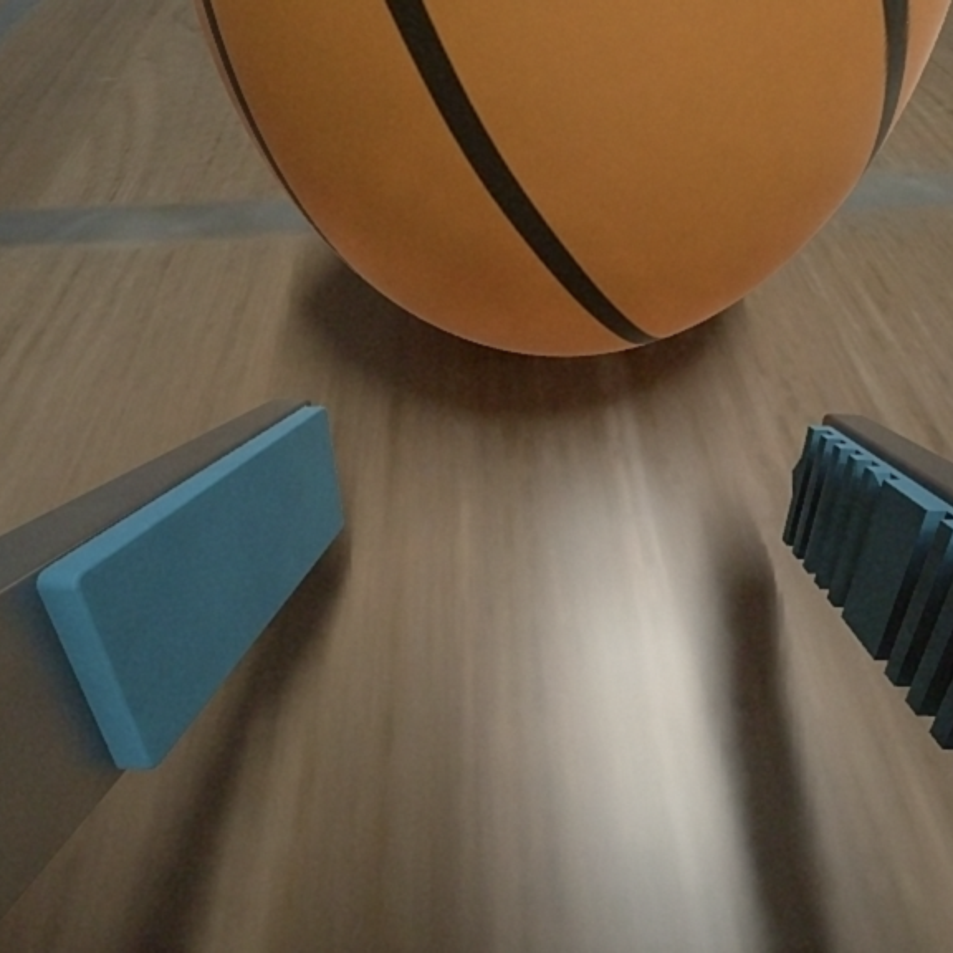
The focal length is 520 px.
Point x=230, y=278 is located 12.6 centimetres from the end effector's fingertips.
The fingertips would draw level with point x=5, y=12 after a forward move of 23.1 centimetres.
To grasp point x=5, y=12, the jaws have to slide left.
